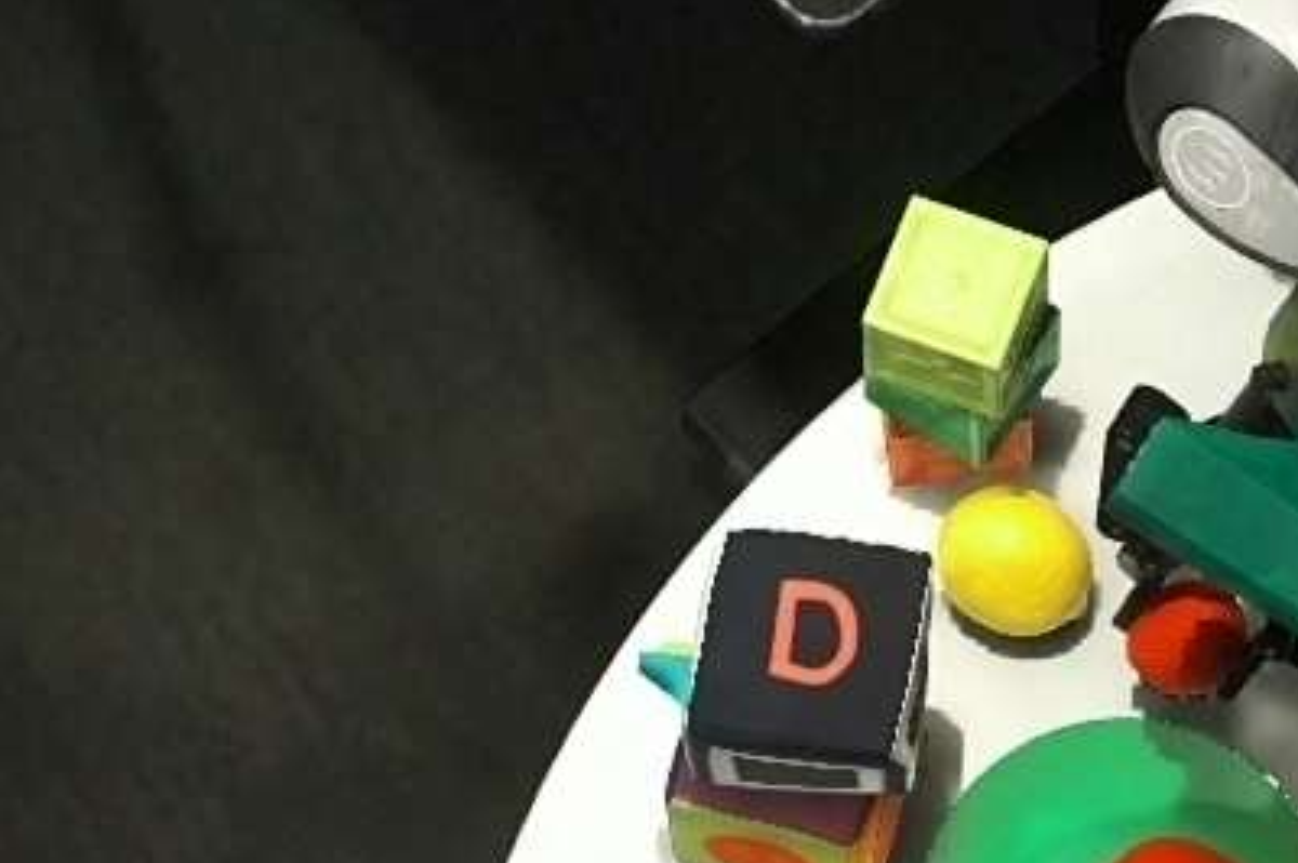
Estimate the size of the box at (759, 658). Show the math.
Actual span ≈ 9.8 cm
Edges: (654, 652), (927, 670)
Apparent span = √((927 − 654)² + (670 − 652)²) = 274 px
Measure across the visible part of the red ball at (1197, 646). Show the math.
Actual span ≈ 3.9 cm
Edges: (1146, 607), (1229, 671)
Apparent span = √((1229 − 1146)² + (671 − 607)²) = 105 px
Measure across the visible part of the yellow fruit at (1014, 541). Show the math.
Actual span ≈ 5.6 cm
Edges: (1014, 486), (1014, 635)
Apparent span = 635 − 486 = 149 px
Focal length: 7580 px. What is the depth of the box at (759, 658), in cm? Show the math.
Depth = focal length × actual span ÷ apparent span = 7580 × 9.8 ÷ 274 = 271.1 cm
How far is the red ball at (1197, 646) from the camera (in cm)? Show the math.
Depth = focal length × actual span ÷ apparent span = 7580 × 3.9 ÷ 105 = 281.5 cm
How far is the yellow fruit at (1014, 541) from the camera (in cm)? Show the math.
Depth = focal length × actual span ÷ apparent span = 7580 × 5.6 ÷ 149 = 284.9 cm
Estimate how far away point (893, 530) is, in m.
2.889
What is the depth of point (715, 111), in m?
3.755
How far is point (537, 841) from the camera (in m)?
2.851
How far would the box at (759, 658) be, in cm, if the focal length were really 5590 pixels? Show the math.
Depth = focal length × actual span ÷ apparent span = 5590 × 9.8 ÷ 274 = 199.9 cm
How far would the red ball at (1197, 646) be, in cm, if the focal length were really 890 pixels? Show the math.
Depth = focal length × actual span ÷ apparent span = 890 × 3.9 ÷ 105 = 33.1 cm
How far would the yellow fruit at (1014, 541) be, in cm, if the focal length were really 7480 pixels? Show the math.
Depth = focal length × actual span ÷ apparent span = 7480 × 5.6 ÷ 149 = 281.1 cm
